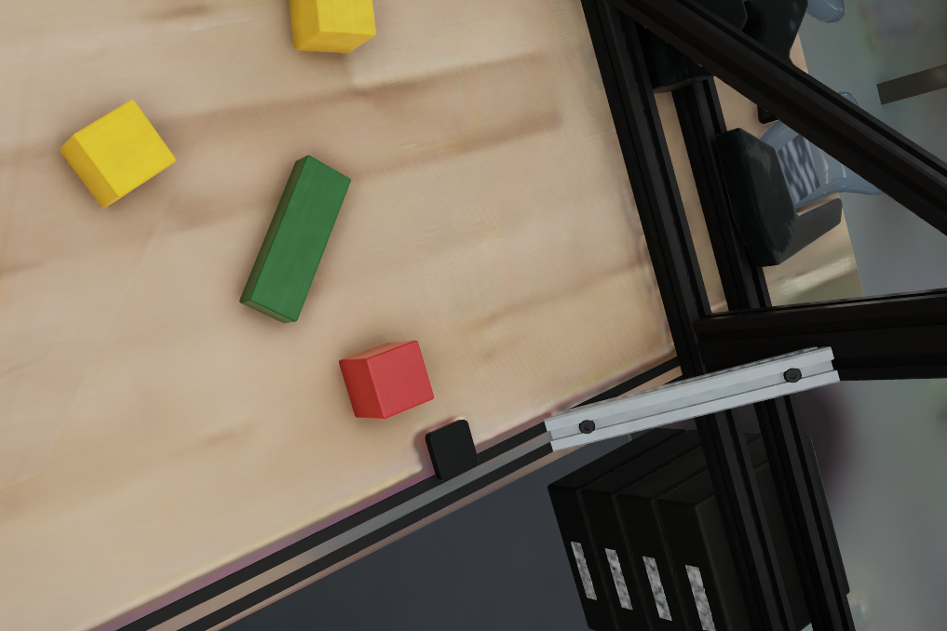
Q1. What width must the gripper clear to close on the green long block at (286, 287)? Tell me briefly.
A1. It measures about 0.028 meters.

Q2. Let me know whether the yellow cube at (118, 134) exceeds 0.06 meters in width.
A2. no

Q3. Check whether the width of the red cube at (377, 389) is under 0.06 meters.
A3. yes

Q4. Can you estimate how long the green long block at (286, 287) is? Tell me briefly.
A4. Roughly 0.078 meters.

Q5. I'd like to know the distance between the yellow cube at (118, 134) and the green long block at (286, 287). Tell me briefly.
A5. About 0.099 meters apart.

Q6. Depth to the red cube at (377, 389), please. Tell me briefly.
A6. I'd estimate 0.448 meters.

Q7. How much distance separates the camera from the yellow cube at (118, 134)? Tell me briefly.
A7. It's roughly 0.391 meters from the lens.

